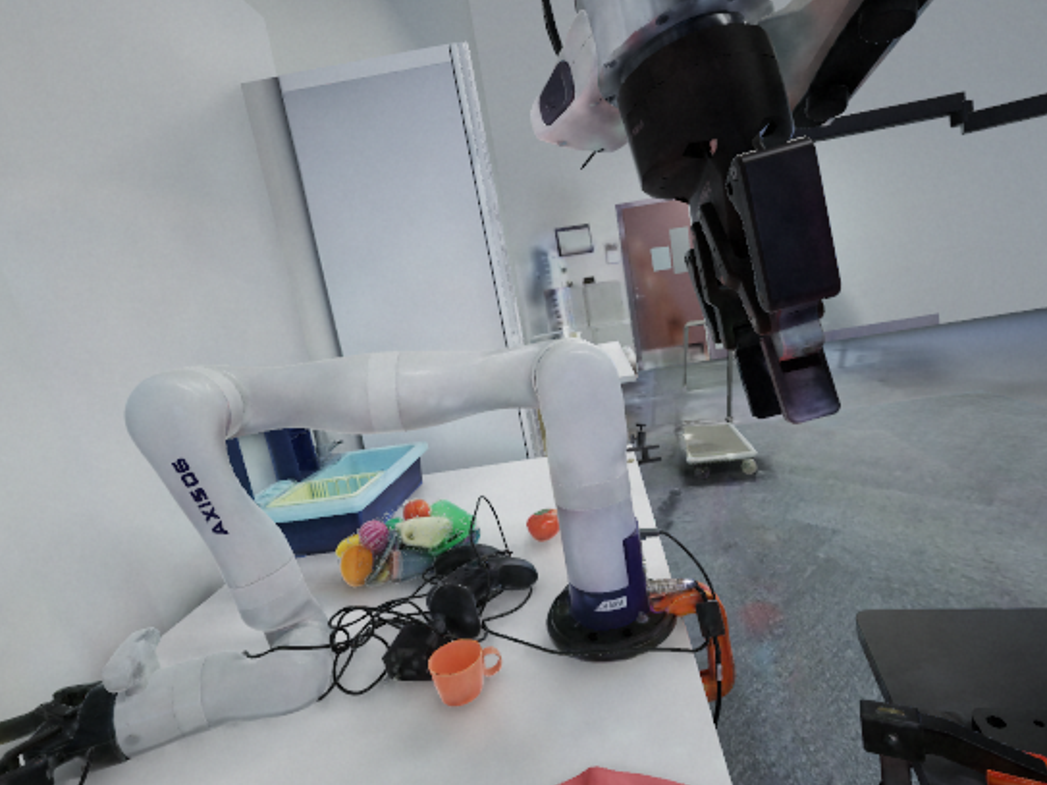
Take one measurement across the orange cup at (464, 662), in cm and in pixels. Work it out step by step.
Actual size: about 6.2 cm
Edge pixels: (456, 640), (478, 695)
Size in the image = sqrt((478 - 456)^2 + (695 - 640)^2) = 59 px
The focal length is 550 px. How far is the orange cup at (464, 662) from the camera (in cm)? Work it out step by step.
Depth = focal length * actual size / size in the image = 550 * 6.2 / 59 = 57.8 cm
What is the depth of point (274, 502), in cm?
104.3
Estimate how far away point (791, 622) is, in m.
1.753
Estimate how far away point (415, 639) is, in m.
0.645
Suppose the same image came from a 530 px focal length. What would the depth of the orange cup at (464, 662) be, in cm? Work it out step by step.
Depth = focal length * actual size / size in the image = 530 * 6.2 / 59 = 55.7 cm
